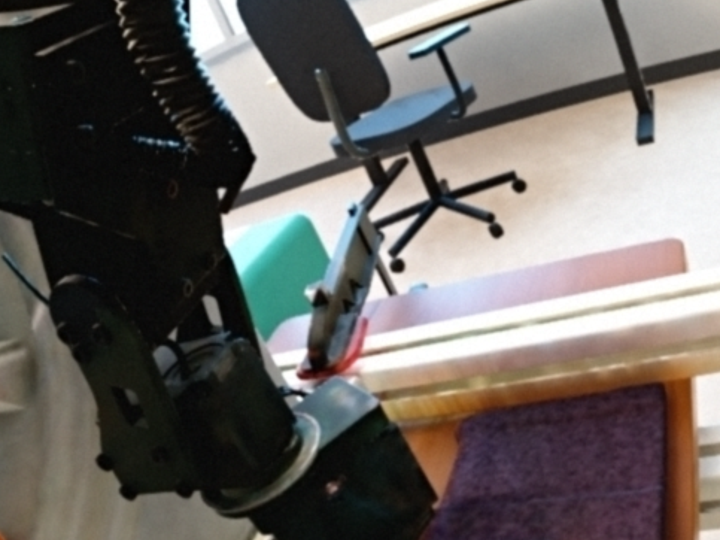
**For my depth test, please say which of the purple cloth located at 498,503 and the spot at pixel 193,422 is the farther object.**
the purple cloth located at 498,503

**From this vantage point, how far off is the spot at pixel 20,221, in centimetres?**
about 26.7 cm

**How far is the spot at pixel 316,337 from where the picture was taken, in centimetres?**
about 40.0 cm

**how far is it the spot at pixel 300,255 to the purple cloth located at 498,503
Give it in centimetres.**
about 41.5 cm

